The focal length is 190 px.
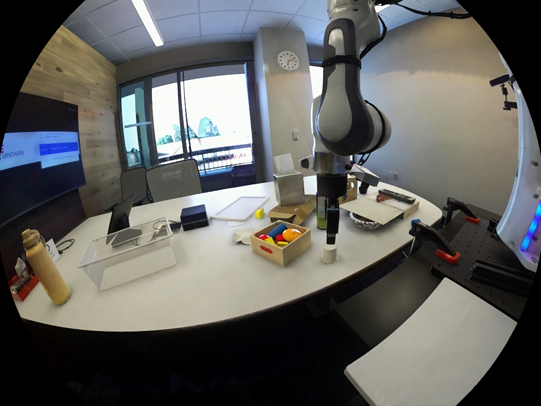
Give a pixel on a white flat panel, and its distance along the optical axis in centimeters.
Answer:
(238,206), 99.1 centimeters

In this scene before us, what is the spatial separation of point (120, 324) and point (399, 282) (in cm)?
57.7

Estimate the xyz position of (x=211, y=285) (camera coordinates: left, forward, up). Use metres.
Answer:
(0.156, 0.447, -0.215)

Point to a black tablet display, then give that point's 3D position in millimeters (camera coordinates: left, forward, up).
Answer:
[121, 211], at (672, 671, -37)

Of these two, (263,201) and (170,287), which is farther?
(263,201)

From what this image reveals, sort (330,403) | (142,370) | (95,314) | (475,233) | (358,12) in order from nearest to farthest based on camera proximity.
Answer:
(358,12) → (475,233) → (95,314) → (330,403) → (142,370)

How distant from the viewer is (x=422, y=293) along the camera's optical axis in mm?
171

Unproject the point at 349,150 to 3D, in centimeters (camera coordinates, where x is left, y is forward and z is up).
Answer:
(-11.9, 26.2, 7.9)

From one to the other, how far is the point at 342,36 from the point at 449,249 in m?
0.37

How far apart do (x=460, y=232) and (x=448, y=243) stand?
0.12 meters

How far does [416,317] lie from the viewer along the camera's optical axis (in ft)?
0.44

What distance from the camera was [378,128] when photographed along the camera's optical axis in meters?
0.26

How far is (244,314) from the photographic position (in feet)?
1.16

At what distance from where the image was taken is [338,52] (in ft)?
0.72

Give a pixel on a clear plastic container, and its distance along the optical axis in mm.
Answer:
(121, 253), 400 mm

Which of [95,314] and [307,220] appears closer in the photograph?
[95,314]

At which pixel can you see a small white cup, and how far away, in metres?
[328, 251], 0.476 metres

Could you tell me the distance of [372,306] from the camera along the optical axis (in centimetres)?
18.0

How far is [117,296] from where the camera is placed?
1.223 ft

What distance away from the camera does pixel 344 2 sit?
192mm

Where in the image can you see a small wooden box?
(263,249)

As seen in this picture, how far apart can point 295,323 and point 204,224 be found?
2.787ft
